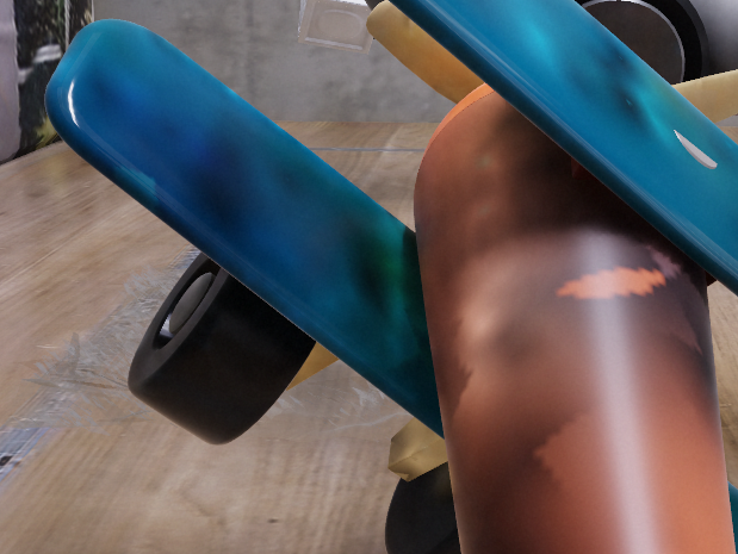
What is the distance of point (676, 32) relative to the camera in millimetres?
426

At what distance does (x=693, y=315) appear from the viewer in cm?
27.9

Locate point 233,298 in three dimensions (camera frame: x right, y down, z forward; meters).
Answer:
(-0.035, 0.005, 0.335)

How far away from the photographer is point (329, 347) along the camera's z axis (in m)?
0.313

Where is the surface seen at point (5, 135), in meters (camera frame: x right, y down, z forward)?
(-0.339, -0.132, 1.223)

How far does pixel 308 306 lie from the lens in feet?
1.022

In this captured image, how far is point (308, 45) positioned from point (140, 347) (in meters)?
1.200

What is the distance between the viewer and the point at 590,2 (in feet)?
1.395

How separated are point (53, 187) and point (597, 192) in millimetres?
872

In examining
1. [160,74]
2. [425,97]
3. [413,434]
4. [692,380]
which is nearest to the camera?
[692,380]

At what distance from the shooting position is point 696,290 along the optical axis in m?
0.291

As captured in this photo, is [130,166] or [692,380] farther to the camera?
[130,166]

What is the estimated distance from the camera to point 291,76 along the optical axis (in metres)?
1.550

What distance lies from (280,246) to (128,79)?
2.15 inches

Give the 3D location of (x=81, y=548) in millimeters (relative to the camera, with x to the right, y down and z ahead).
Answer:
(-95, 90, 436)

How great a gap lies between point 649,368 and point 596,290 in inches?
0.93

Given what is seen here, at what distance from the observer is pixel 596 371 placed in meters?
0.252

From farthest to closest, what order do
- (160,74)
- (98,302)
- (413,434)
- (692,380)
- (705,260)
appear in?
(98,302)
(413,434)
(160,74)
(705,260)
(692,380)

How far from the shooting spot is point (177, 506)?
469 mm

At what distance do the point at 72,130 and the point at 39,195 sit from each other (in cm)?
80.2

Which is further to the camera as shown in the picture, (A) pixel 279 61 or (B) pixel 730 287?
(A) pixel 279 61

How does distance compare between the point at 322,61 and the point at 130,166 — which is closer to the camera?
the point at 130,166

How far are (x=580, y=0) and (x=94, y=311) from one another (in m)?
0.384
